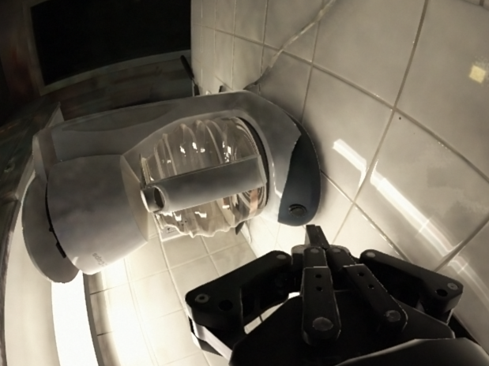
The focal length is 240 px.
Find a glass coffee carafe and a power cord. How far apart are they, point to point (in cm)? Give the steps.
Glass coffee carafe: pixel (217, 172), depth ≈ 19.1 cm
Power cord: pixel (324, 11), depth ≈ 17.3 cm
Offset in the image plane ≈ 17.6 cm
Depth offset = 19.1 - 17.3 = 1.8 cm
Distance = √(offset in the image plane² + depth offset²) = √(17.6² + 1.8²) = 17.7 cm
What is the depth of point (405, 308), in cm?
7.5
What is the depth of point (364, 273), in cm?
9.2
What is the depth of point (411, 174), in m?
0.171
